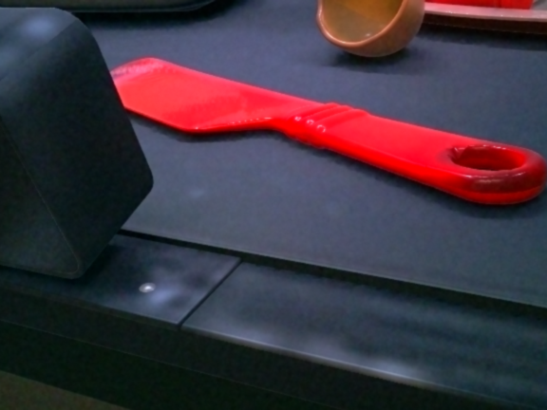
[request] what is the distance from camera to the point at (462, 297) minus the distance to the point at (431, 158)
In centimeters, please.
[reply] -4.1 cm
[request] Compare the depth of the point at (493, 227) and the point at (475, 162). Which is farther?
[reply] The point at (475, 162)
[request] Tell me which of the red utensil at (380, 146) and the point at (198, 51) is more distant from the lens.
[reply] The point at (198, 51)
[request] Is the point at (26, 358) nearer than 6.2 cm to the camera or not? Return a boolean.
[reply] False
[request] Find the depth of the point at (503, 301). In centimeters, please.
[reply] 12.2 cm
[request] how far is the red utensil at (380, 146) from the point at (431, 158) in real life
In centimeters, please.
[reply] 1.6 cm
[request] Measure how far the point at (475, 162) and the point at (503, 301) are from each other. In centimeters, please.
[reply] 5.9 cm
